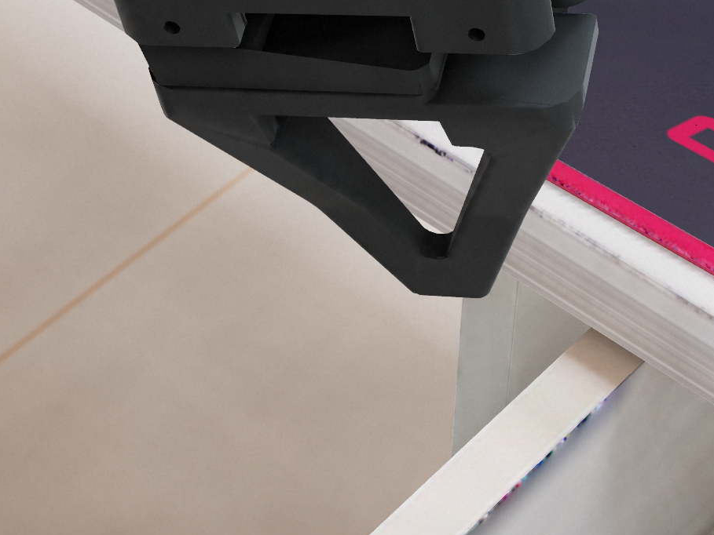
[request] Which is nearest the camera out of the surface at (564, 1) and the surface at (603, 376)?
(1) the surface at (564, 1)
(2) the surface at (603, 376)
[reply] 1
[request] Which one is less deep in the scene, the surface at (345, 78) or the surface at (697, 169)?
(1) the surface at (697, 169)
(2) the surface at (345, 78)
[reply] 2
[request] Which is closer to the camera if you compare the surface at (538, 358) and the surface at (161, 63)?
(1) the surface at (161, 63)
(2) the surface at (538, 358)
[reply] 1
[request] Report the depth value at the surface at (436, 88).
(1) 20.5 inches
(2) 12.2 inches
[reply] 2
